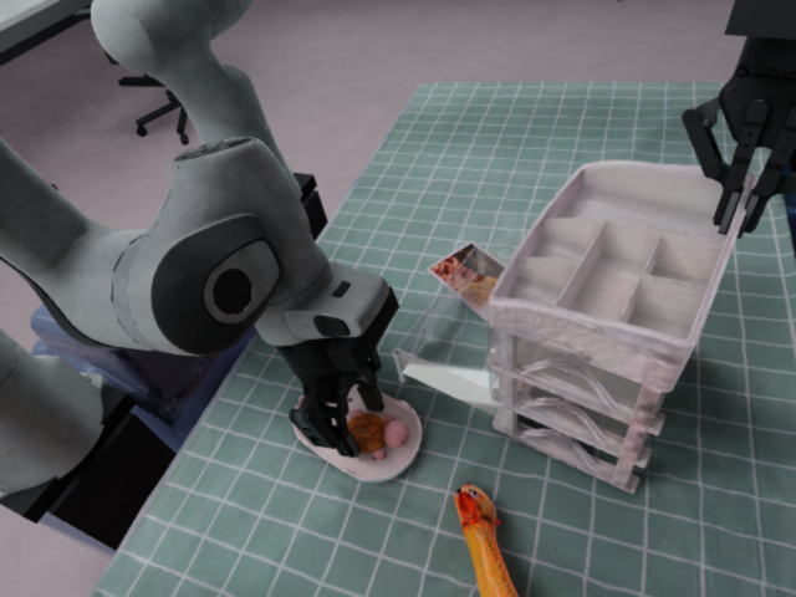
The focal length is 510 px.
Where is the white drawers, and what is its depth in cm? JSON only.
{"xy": [613, 271], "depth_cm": 46.3}
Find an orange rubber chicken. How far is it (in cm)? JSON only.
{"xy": [479, 539], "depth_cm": 46.0}
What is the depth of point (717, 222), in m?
0.435
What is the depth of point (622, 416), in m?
0.432
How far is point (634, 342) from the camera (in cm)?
36.3
